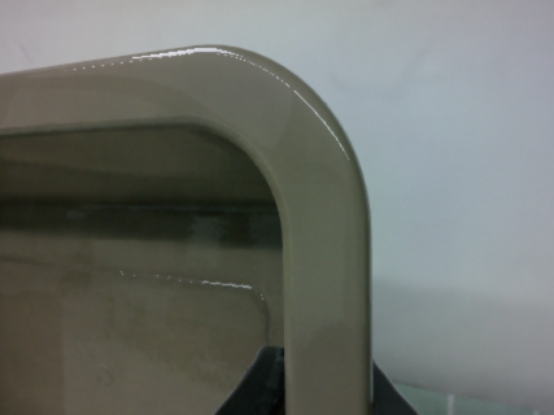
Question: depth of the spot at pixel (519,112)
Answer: 229 mm

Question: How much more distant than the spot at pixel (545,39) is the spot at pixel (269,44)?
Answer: 52 mm

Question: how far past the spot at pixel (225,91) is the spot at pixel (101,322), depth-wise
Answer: 141 mm

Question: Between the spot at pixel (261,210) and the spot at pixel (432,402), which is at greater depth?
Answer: The spot at pixel (432,402)

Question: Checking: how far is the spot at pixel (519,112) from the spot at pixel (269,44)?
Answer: 133 mm

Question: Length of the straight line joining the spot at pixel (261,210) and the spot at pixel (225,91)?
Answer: 101 mm

